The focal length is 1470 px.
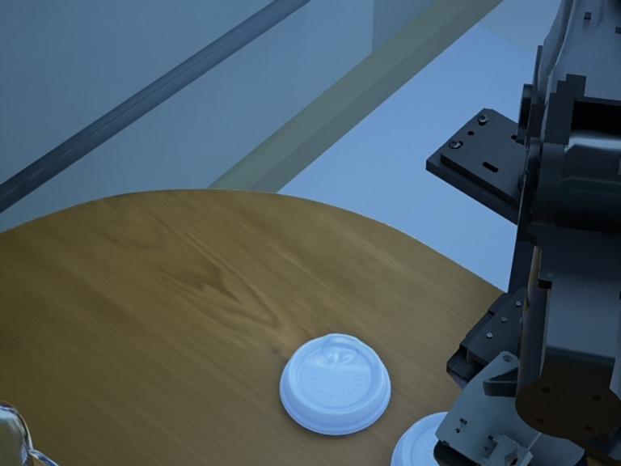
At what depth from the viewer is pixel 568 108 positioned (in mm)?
762

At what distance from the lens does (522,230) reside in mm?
797

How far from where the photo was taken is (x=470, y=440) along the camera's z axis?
0.864 m

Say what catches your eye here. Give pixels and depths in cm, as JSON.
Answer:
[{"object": "white lid", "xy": [329, 370], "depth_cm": 108.0}]

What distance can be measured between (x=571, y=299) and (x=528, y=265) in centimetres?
47.4

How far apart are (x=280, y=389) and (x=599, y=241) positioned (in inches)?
14.12

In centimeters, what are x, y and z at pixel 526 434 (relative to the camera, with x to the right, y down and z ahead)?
(12.6, 11.8, 85.5)

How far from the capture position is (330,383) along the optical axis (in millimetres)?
1073

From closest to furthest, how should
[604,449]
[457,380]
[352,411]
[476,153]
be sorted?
[604,449]
[457,380]
[352,411]
[476,153]

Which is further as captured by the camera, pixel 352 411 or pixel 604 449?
pixel 352 411

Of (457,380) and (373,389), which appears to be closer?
(457,380)

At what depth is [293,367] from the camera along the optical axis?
107.8 centimetres

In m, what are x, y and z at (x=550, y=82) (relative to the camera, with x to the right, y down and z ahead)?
(0.127, -0.080, 0.780)

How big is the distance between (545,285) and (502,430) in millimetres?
120

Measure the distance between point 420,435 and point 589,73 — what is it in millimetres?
338

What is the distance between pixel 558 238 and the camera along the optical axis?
796 millimetres

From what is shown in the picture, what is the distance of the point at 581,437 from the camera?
79.0 centimetres

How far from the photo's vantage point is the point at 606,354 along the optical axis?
74.4cm
